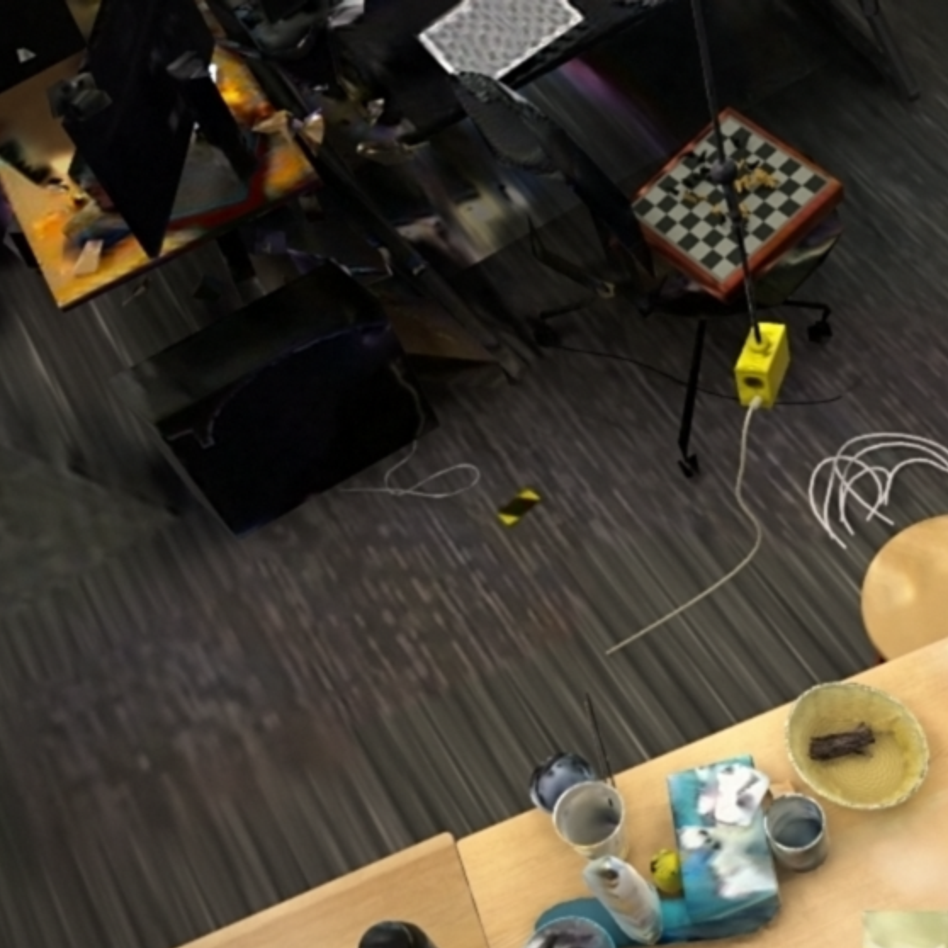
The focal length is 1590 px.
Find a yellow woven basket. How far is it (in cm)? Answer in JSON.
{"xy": [901, 761], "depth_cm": 216.9}
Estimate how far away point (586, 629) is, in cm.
348.2
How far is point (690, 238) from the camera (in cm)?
344.4
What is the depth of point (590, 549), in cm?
359.5
